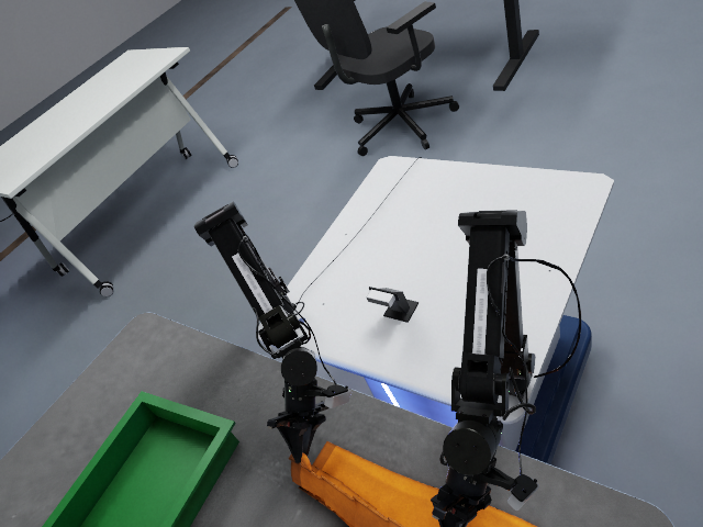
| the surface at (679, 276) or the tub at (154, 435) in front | the tub at (154, 435) |
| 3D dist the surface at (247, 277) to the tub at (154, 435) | 1.7 ft |
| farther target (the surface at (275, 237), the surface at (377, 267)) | the surface at (275, 237) |
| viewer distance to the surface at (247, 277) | 3.4 ft |
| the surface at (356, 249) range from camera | 4.9 ft |
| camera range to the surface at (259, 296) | 3.4 ft |
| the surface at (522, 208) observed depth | 4.7 ft |
